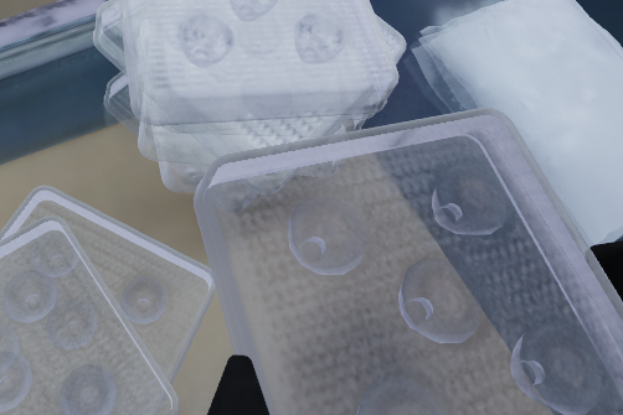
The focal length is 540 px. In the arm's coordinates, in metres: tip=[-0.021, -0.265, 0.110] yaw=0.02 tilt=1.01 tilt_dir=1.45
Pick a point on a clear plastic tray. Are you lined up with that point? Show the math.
Clear plastic tray: at (72, 368)
Spot straight below the gripper: (177, 408)
Error right in the image ≈ -0.046 m
Error up in the image ≈ 0.012 m
Image right, in the arm's axes = (cos(yaw), sin(yaw)) = (cos(0.02), sin(0.02)) = (1.000, 0.020)
Image up, in the arm's axes = (-sin(yaw), cos(yaw)) = (-0.020, 1.000)
Move = error right × image right + error up × image up = -0.046 × (1.000, 0.020) + 0.012 × (-0.020, 1.000) = (-0.046, 0.011) m
New position = tip + move = (-0.021, -0.265) + (-0.046, 0.011) = (-0.067, -0.254) m
Distance to move = √((-0.046)² + 0.011²) = 0.047 m
Lined up (within 0.02 m)? 0.047 ≥ 0.02, so no
